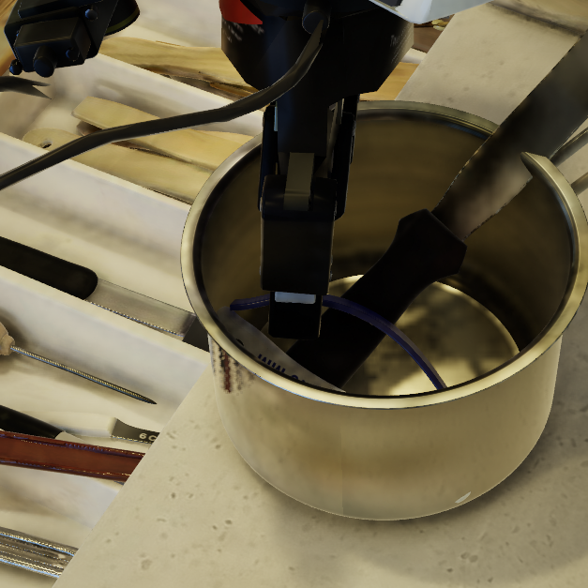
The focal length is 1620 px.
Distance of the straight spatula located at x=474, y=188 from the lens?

718 millimeters

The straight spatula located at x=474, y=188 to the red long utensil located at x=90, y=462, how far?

280 millimeters

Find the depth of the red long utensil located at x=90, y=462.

871 millimeters

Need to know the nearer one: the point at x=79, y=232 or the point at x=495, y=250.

the point at x=495, y=250

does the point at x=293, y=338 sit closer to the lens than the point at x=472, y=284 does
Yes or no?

yes

